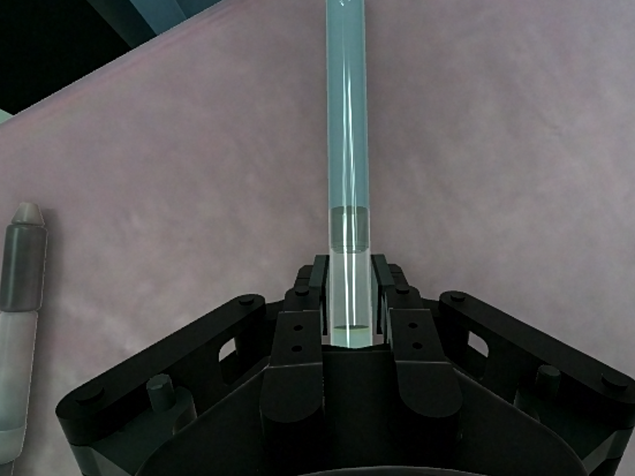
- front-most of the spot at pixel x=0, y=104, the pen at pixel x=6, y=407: The pen at pixel x=6, y=407
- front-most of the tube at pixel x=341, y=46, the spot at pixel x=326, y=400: The spot at pixel x=326, y=400
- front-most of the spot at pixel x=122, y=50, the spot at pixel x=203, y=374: The spot at pixel x=203, y=374
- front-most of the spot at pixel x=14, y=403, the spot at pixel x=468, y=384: The spot at pixel x=468, y=384
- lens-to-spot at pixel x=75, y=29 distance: 33 cm
